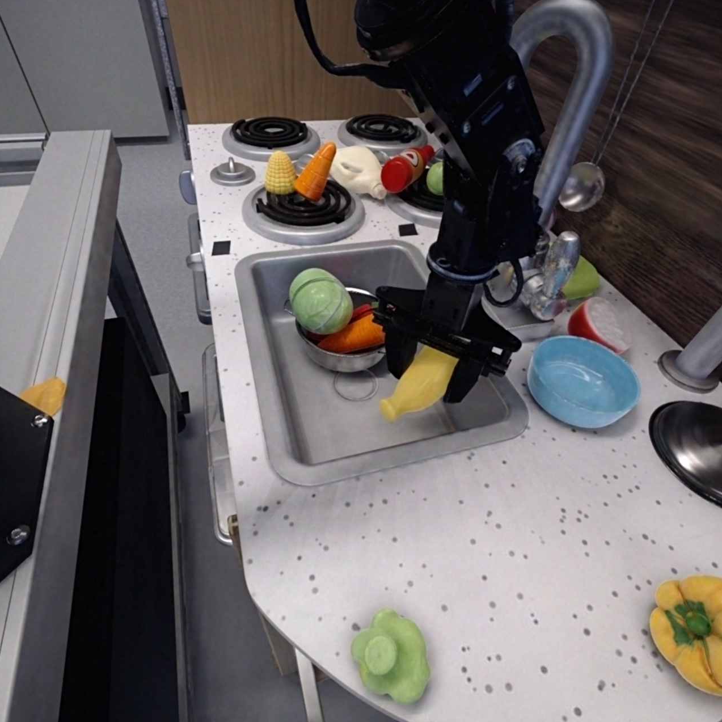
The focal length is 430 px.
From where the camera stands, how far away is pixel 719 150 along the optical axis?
1.085 feet

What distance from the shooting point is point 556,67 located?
46.2 centimetres

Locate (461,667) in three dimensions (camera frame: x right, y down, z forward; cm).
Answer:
(4.9, 14.9, 21.2)

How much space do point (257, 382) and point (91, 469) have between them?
8.47 inches

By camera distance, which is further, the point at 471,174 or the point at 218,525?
the point at 218,525

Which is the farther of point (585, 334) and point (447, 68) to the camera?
point (585, 334)

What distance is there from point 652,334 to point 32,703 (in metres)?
0.483

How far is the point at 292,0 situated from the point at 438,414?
0.588 metres

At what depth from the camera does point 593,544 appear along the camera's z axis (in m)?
0.258

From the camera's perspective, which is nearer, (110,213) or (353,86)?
(110,213)

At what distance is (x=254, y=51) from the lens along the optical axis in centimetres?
61.1

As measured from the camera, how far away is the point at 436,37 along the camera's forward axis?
6.03 inches

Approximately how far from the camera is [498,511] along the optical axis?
10.55 inches

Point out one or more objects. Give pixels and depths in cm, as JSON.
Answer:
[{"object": "ladle", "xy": [582, 185], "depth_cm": 42.6}, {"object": "light blue bowl", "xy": [577, 383], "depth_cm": 34.4}, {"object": "green broccoli", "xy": [391, 664], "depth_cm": 17.5}]

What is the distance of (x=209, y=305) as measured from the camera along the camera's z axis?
1.863ft

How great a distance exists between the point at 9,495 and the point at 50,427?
0.040 metres

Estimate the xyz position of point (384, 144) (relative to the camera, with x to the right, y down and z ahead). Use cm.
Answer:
(3.3, -31.1, 62.4)

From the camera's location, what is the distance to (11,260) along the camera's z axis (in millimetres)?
338
